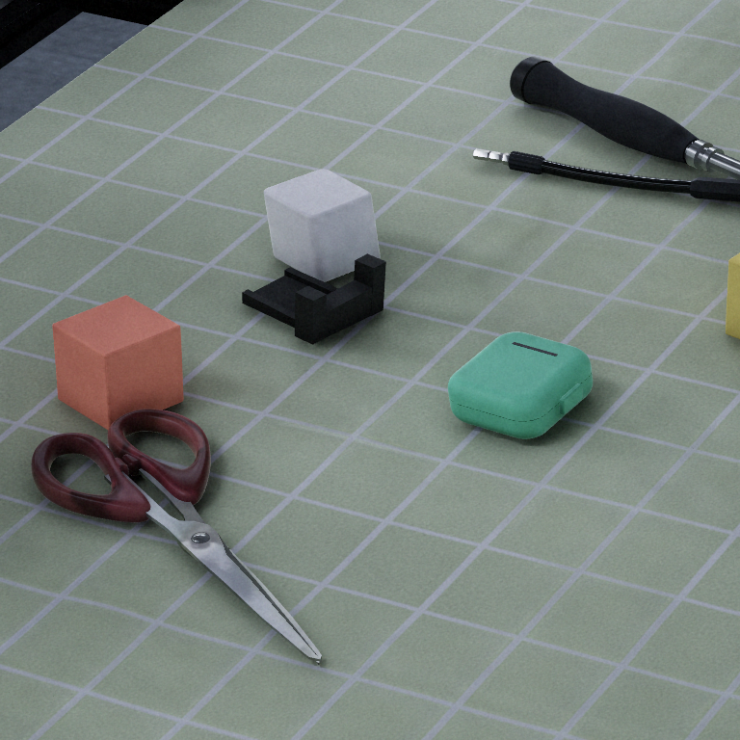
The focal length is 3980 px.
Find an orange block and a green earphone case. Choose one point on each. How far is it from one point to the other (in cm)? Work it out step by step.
Orange block: at (115, 341), depth ≈ 148.1 cm
Green earphone case: at (504, 403), depth ≈ 147.2 cm
Gap in the image plane ≈ 14.7 cm
Depth gap = 148.1 - 147.2 = 0.9 cm
Total distance = sqrt(gap in the image plane^2 + depth gap^2) = sqrt(14.7^2 + 0.9^2) = 14.7 cm
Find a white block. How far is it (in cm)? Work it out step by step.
Pixel: (344, 231)
Edges: (269, 234), (374, 217)
Size in pixels = sqrt((374 - 269)^2 + (234 - 217)^2) = 106 px
True size ≈ 4.3 cm
Distance = focal length * true size / size in pixels = 3980 * 4.3 / 106 = 161.5 cm
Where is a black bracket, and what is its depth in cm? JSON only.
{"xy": [285, 294], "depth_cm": 157.6}
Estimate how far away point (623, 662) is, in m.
1.353
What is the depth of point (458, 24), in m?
1.805
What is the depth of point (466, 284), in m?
1.589
